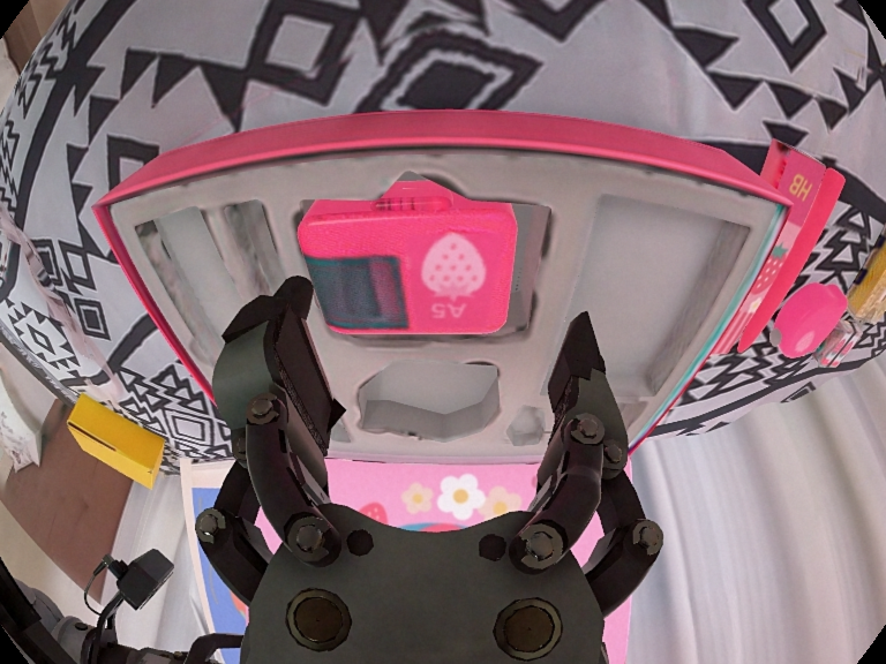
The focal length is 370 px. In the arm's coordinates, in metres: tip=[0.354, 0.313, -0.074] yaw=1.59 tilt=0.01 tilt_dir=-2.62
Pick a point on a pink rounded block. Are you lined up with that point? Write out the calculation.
Pink rounded block: pixel (798, 329)
Spot straight below the gripper: (444, 283)
Offset right in the picture: about 0.293 m
Offset up in the picture: about -0.052 m
Picture right, in the arm's axes = (cos(yaw), sin(yaw)) = (cos(1.59), sin(1.59)) = (-0.019, 1.000)
Picture up, in the arm's axes = (-sin(yaw), cos(yaw)) = (-1.000, -0.019)
Move = offset right * picture right + offset up * picture up = 0.293 * (-0.019, 1.000) + (-0.052) * (-1.000, -0.019) = (0.046, 0.294) m
Target = tip + move = (0.354, 0.313) + (0.046, 0.294) = (0.400, 0.607) m
Length of the move = sqrt(0.046^2 + 0.294^2) = 0.298 m
Lined up (within 0.02 m)? 0.298 >= 0.02, so no
